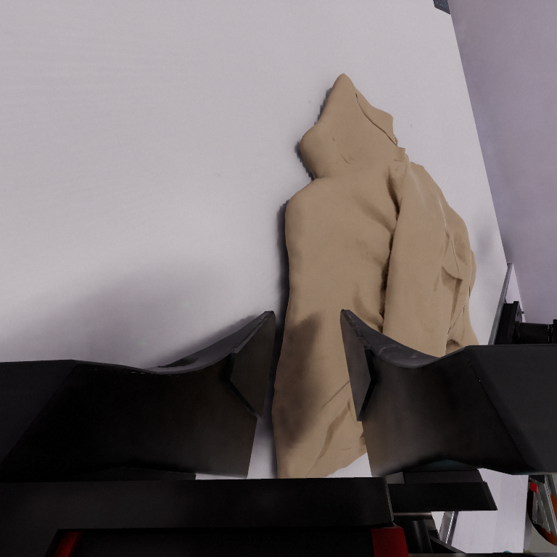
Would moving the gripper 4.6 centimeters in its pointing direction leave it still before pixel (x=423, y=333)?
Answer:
no
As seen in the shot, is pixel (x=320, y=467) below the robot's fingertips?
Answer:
Yes.
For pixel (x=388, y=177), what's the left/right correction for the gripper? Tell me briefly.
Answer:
8.0 centimeters right, approximately.
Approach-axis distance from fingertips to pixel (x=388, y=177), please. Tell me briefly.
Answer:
Looks like 13.9 centimeters.
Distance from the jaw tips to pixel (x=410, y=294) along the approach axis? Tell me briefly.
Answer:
About 4.8 centimeters, forward only.
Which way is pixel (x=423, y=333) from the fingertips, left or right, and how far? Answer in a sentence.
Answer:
I'd say 11.2 centimeters right.
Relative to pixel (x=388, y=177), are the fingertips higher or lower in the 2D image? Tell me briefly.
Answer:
In the 2D image, the fingertips appear lower than pixel (x=388, y=177).
